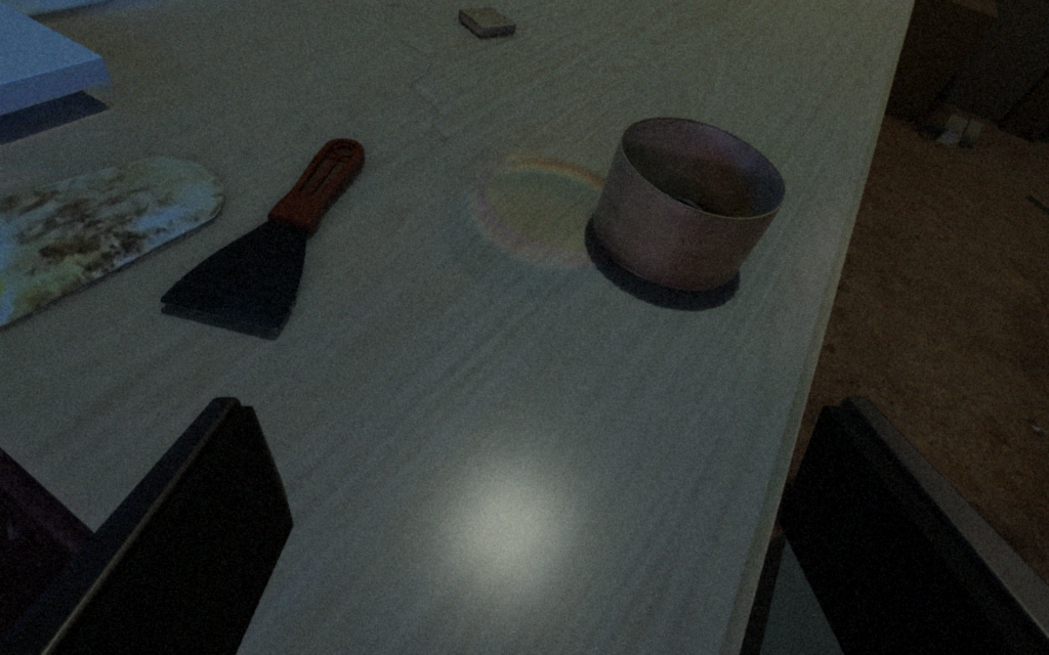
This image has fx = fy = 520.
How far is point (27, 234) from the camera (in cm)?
28.1
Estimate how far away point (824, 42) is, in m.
0.782
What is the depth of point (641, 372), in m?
0.301
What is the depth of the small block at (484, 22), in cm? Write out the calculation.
Real span ≈ 5.5 cm
Endpoints: (463, 22), (513, 22)
Span in pixels = 513 - 463 = 50 px
Depth = focal length × real span / span in pixels = 520 × 5.5 / 50 = 57.2 cm
